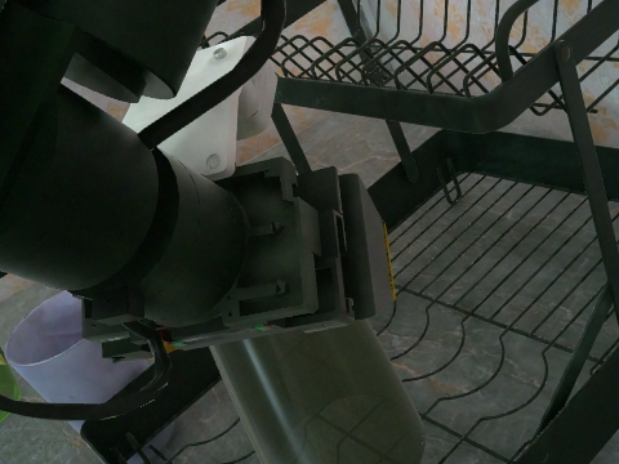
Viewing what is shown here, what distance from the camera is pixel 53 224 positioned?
0.223 m

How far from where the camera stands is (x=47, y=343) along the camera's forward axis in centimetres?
64.2

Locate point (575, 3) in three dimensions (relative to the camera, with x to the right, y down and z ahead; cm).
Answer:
(21.1, -18.1, 66.9)

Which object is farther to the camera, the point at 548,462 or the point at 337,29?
the point at 337,29

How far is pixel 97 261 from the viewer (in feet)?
0.804

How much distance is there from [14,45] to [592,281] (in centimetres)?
49.5

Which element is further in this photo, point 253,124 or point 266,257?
point 253,124

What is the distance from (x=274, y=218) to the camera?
308 mm

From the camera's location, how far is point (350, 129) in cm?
98.1

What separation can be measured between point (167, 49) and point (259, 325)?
110 mm

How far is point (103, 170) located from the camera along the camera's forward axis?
0.232 metres

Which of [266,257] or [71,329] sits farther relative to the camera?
[71,329]

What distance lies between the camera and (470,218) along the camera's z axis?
0.742 m

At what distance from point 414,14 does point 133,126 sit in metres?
0.683

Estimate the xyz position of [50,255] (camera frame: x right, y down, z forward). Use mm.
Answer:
(-72, 7, 232)

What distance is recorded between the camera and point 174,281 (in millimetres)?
277

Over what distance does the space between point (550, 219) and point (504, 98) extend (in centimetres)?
34.8
